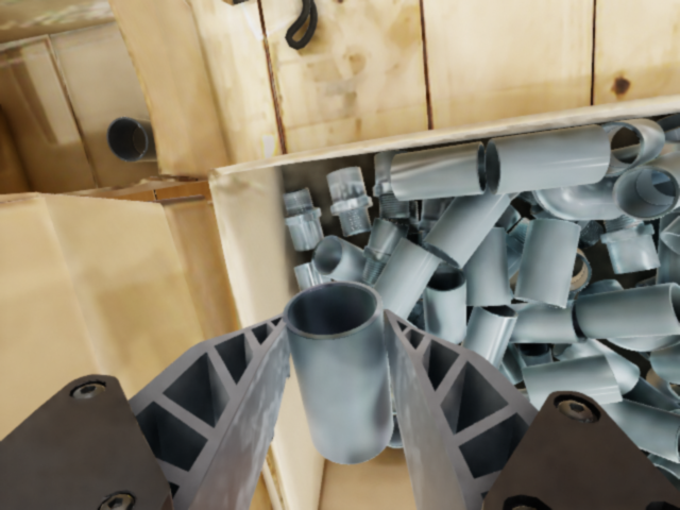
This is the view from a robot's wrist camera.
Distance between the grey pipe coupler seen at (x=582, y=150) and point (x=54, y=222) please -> approximately 21 centimetres
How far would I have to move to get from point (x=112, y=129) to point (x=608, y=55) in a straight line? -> approximately 33 centimetres
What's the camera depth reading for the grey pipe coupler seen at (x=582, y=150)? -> approximately 17 centimetres
